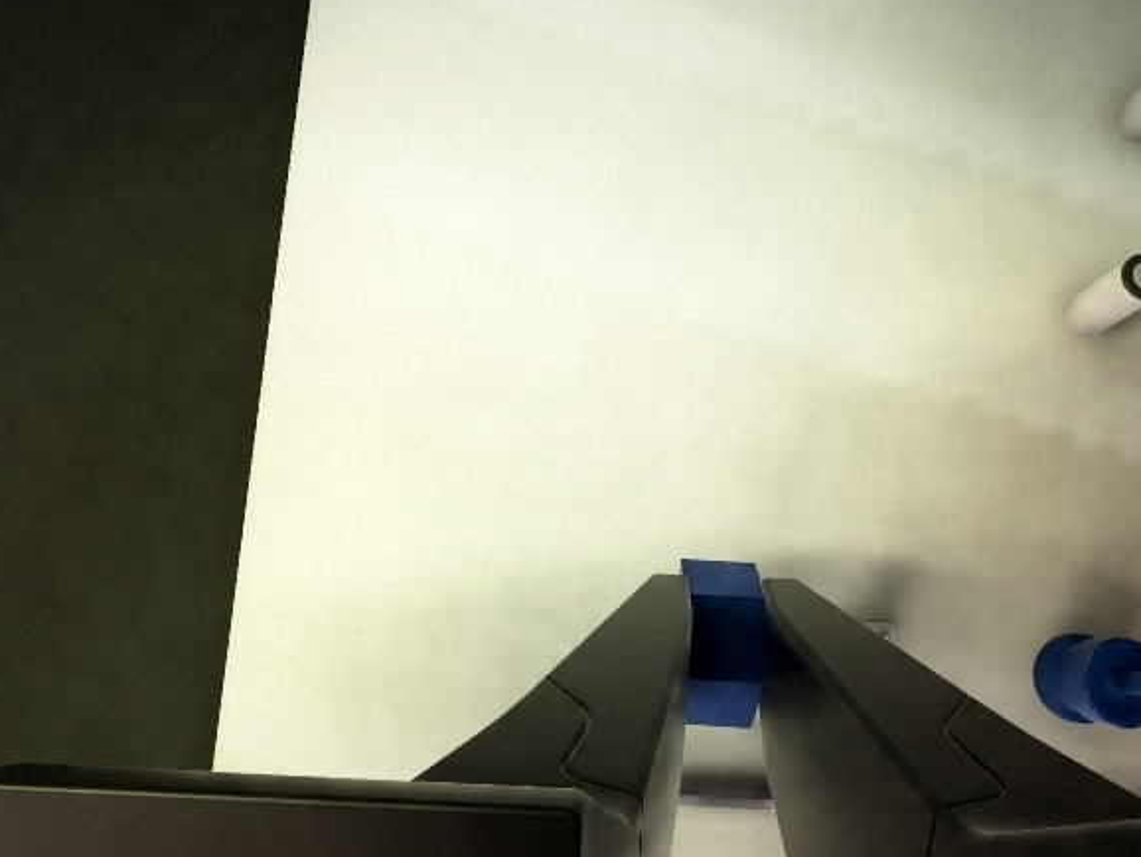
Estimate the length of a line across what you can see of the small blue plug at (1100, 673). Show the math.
Physical span ≈ 1.3 cm
Opposite edges: (1096, 722), (1104, 637)
Apparent span = √((1104 - 1096)² + (722 - 637)²) = 85 px
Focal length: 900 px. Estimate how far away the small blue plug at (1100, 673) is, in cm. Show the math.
Distance from the camera = focal length · physical span / apparent span = 900 · 1.3 / 85 = 13.8 cm
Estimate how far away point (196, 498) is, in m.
0.156
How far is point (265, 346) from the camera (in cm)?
16.1
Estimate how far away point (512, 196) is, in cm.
16.1
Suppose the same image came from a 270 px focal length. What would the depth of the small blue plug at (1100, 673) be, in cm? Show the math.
Distance from the camera = focal length · physical span / apparent span = 270 · 1.3 / 85 = 4.1 cm
